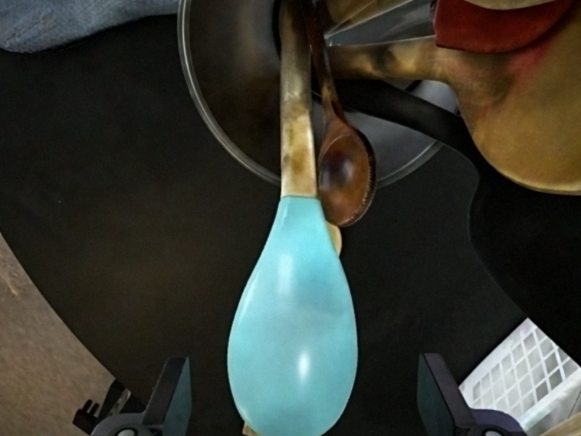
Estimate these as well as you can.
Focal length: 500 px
The distance between the camera and the dark spoon located at (342,178) comes out to 25.1 centimeters.
By my estimate, the blue spoon located at (306,391) is 20.6 centimeters from the camera.
The surface at (556,73) is at a depth of 14.8 centimeters.
The distance between the lens and the surface at (266,270) is 21.4 centimeters.
The surface at (326,110) and the blue spoon located at (306,391) sit about 14.3 centimeters from each other.
The range from the camera to the surface at (326,110) is 26.7 centimeters.
